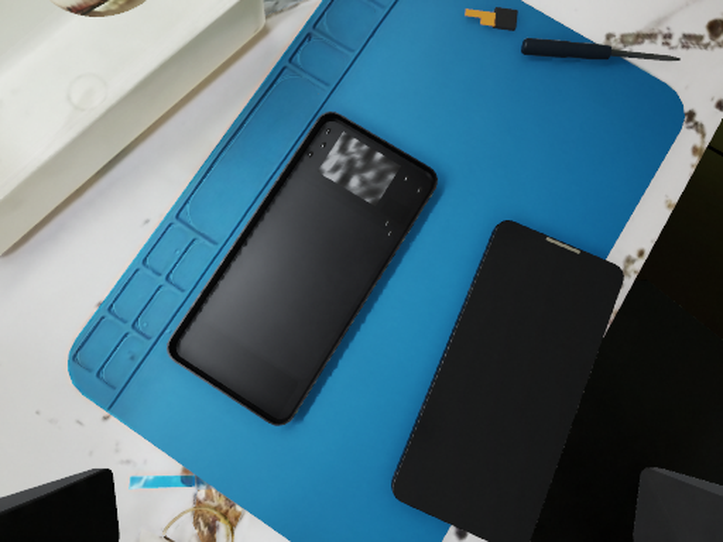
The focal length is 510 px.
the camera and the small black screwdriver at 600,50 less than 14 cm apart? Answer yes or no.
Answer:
no
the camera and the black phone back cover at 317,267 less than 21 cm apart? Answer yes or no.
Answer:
no
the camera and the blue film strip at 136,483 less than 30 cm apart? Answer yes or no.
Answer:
yes
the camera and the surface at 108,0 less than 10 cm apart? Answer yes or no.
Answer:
no
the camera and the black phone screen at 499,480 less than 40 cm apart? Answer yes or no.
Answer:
yes
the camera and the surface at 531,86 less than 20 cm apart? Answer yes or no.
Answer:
no
